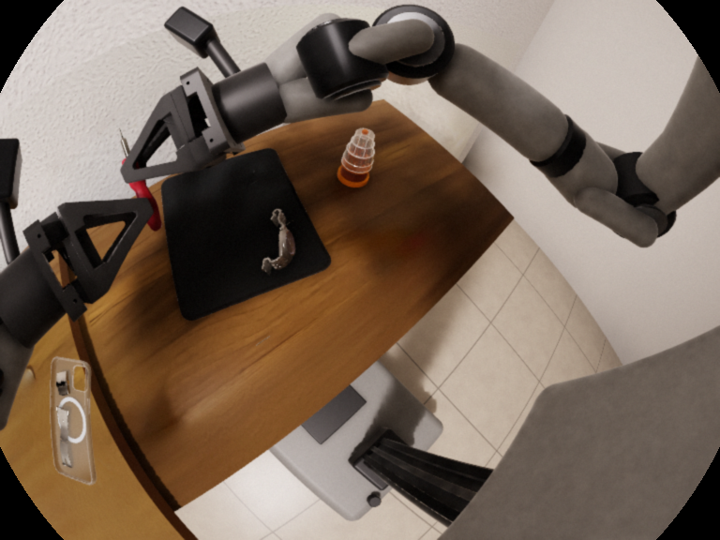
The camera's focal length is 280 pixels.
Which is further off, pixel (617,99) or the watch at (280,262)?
Pixel (617,99) is deeper.
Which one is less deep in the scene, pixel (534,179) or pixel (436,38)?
Pixel (436,38) is closer.
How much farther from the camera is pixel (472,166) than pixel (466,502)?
Around 146 cm, I think.
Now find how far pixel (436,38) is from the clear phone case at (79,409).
That's roughly 52 cm.
